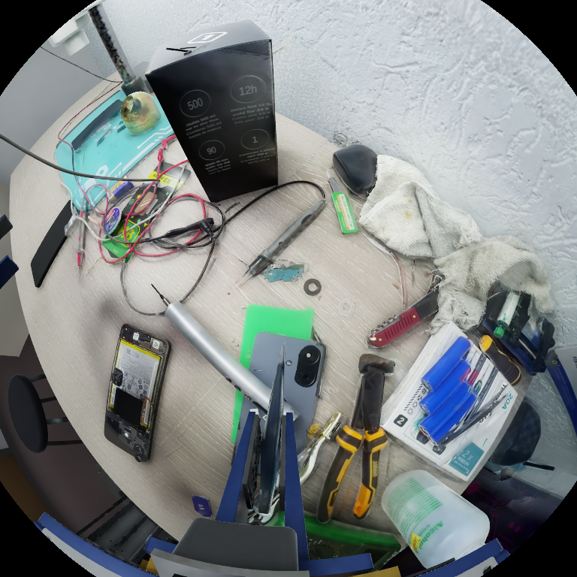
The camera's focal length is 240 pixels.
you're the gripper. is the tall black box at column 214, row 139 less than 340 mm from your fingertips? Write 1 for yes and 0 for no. 1
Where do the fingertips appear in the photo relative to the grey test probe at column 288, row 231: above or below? Below.
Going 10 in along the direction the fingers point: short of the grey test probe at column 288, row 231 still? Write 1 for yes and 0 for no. 0
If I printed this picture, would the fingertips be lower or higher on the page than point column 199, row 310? Lower.
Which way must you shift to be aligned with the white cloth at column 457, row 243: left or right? Right.
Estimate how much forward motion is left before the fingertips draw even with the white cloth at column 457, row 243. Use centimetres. ~11.0 cm.
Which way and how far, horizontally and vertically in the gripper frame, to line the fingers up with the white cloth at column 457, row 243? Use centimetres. Right by 19.6 cm / up by 11.8 cm.
